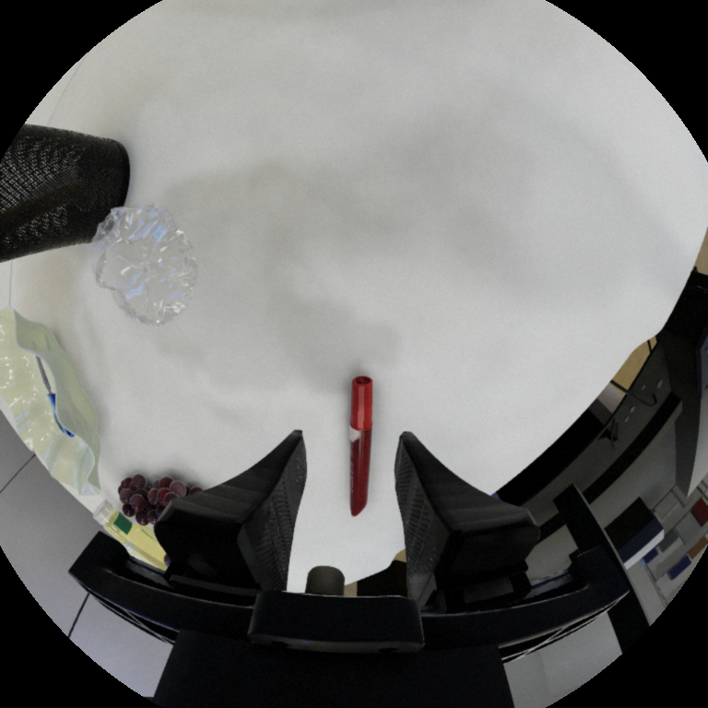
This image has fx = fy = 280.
Could you check which is nearer to the camera, the clear plastic sheet at (135, 257) or the dark red tube at (357, 479)?
Options: the dark red tube | the clear plastic sheet
-> the clear plastic sheet
Quick one: depth of the black mesh pen holder at (83, 226)?
Options: 6cm | 15cm | 10cm | 23cm
-> 10cm
Okay, how far behind the point at (89, 266) does the point at (395, 577) sit?
Options: 20cm | 10cm | 5cm | 3cm
-> 20cm
Estimate how far from the lens the point at (447, 132) is.
Options: 11cm | 6cm
-> 11cm
Which is at less depth: the point at (416, 82) or the point at (251, 408)?
Options: the point at (251, 408) | the point at (416, 82)
-> the point at (416, 82)
How far from the camera would you say the point at (394, 301) is?
Options: 10cm | 15cm | 6cm
-> 15cm
